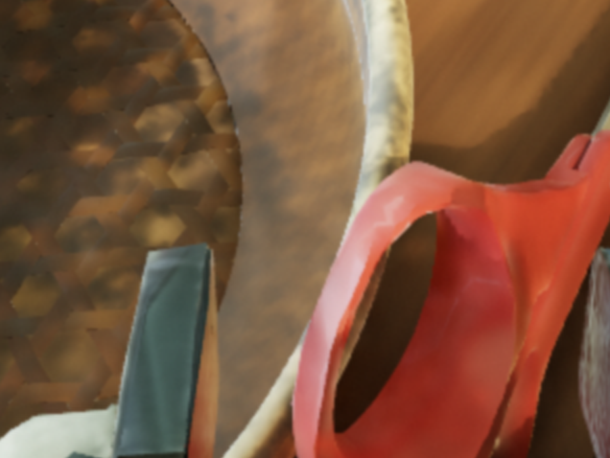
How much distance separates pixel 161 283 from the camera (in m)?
0.140

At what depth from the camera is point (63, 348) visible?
243 millimetres

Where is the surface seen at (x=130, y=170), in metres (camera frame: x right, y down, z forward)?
(-0.035, -0.012, 0.262)

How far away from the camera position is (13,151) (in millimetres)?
266

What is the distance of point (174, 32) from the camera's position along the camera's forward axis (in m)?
0.282

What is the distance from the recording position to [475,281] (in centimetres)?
19.9

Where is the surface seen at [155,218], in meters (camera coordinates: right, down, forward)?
(-0.029, -0.002, 0.256)

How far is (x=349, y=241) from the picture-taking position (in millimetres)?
172

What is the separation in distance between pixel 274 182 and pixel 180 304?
12.0 cm

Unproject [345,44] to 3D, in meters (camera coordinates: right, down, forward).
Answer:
(0.008, -0.037, 0.260)

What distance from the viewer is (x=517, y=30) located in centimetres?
29.0

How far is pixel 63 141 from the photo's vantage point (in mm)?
266

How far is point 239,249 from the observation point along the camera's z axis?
0.250 m
